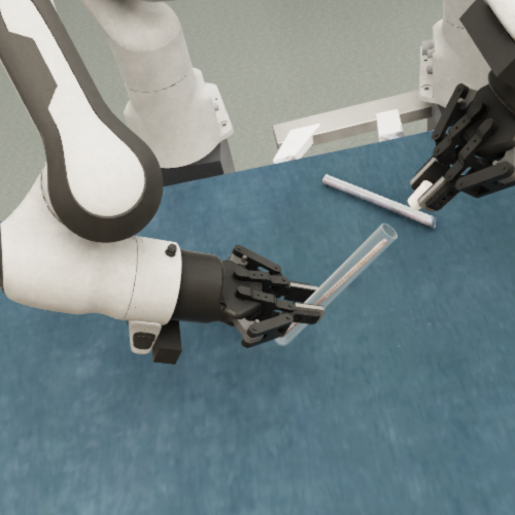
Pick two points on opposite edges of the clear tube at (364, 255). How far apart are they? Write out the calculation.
Physical span ≈ 12.0 cm
Opposite edges: (315, 304), (392, 228)
Apparent span = √((392 - 315)² + (304 - 228)²) = 108 px
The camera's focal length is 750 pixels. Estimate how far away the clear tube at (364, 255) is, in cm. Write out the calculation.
Depth = focal length · physical span / apparent span = 750 · 12.0 / 108 = 83.3 cm
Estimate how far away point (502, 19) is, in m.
0.594
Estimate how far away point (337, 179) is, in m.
1.119
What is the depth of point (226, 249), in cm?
108.9
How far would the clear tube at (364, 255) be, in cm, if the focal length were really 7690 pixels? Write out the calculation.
Depth = focal length · physical span / apparent span = 7690 · 12.0 / 108 = 854.4 cm
